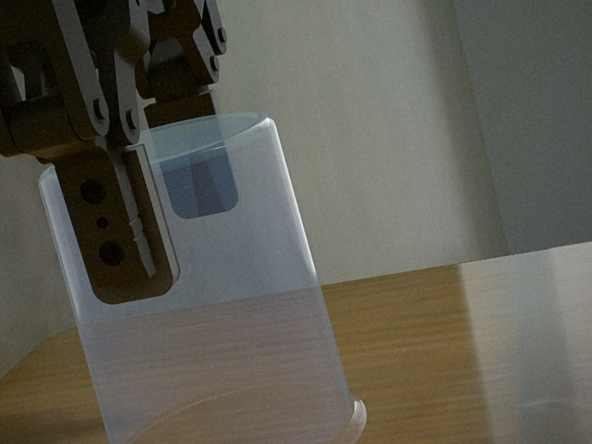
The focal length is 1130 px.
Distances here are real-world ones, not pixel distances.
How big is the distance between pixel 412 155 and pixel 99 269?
4.727ft

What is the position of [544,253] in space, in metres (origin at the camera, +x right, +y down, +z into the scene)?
(0.099, 0.013, 0.452)

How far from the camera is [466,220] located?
2241 millimetres

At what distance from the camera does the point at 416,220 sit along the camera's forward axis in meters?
1.614

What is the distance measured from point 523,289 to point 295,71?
679 mm

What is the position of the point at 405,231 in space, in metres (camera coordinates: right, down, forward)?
(0.145, 0.013, 1.505)

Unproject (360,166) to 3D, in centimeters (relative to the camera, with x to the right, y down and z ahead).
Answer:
(7.3, -6.3, 128.8)

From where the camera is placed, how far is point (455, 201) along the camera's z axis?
2.128 m

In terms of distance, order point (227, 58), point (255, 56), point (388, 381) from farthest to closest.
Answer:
point (255, 56) > point (227, 58) > point (388, 381)

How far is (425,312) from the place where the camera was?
0.417 m

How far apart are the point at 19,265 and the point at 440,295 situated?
18.5 cm

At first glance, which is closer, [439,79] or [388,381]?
[388,381]

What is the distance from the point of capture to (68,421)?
0.392 m

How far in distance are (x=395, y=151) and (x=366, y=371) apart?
1.196 meters

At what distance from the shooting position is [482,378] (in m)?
0.347

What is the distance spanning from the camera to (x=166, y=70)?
34.7cm

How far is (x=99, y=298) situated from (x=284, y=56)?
0.770 metres

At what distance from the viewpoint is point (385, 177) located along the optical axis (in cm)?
143.1

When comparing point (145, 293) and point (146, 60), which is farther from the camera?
point (146, 60)

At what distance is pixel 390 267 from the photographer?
1346 mm

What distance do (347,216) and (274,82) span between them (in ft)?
0.750

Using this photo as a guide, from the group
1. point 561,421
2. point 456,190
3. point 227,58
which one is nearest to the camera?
point 561,421

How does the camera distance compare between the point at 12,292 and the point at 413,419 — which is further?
the point at 12,292
